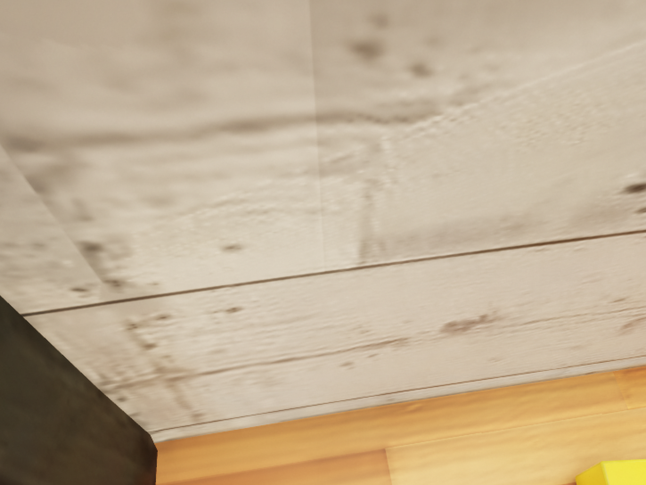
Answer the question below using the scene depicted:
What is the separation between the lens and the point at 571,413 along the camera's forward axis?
242mm

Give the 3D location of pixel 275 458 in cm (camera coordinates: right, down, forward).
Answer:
(-2.1, 9.8, 23.5)

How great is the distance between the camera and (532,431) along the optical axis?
0.238 meters

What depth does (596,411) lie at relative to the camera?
24.2 centimetres

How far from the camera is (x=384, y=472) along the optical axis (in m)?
0.230

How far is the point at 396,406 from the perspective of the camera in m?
0.247

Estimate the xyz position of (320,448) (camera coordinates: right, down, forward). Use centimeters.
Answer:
(-0.1, 9.5, 23.7)

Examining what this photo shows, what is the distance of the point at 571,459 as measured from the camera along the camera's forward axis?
22.9 centimetres

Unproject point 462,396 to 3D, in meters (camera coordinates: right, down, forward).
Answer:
(0.066, 0.075, 0.249)

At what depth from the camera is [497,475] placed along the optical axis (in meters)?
0.227

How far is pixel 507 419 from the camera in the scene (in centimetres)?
24.1

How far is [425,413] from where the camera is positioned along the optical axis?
0.803 ft
